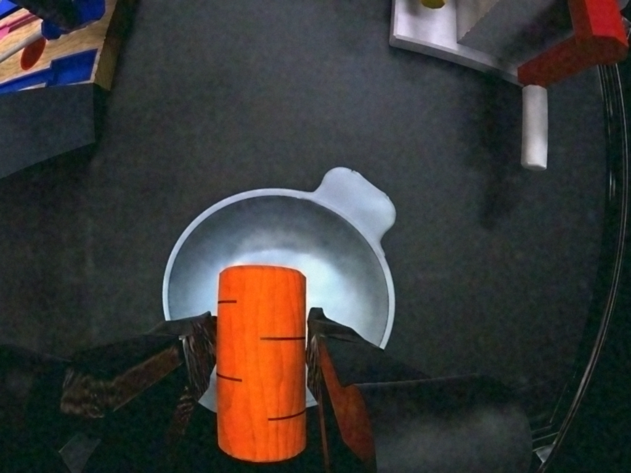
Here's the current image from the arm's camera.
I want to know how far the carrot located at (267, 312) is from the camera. Roughly 82 millimeters.
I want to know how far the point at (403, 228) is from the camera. Roughly 195 millimeters.
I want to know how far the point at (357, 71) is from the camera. Roughly 182 millimeters.
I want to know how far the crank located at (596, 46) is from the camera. Roughly 76 millimeters.
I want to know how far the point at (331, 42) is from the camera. Roughly 180 millimeters.
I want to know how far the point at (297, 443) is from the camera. Roughly 76 millimeters.
